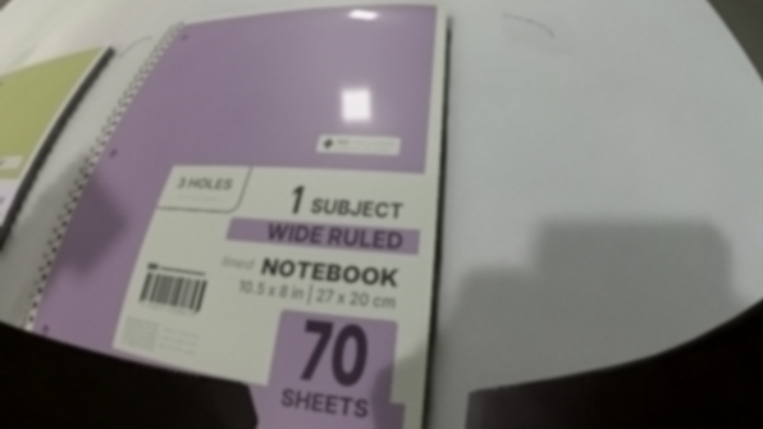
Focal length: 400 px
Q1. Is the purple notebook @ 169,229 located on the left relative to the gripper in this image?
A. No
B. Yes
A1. B. Yes

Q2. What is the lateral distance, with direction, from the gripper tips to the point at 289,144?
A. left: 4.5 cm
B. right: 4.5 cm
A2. A. left: 4.5 cm

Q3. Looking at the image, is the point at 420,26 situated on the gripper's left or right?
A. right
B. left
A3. A. right

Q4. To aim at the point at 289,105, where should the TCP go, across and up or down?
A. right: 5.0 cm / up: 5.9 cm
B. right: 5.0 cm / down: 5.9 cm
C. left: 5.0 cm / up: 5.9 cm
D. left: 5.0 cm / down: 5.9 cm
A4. C. left: 5.0 cm / up: 5.9 cm

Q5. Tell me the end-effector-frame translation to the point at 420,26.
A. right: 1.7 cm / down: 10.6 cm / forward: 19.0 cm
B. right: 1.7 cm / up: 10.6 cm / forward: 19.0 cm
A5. B. right: 1.7 cm / up: 10.6 cm / forward: 19.0 cm

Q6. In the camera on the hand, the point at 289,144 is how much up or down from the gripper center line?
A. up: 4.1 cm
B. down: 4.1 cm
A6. A. up: 4.1 cm

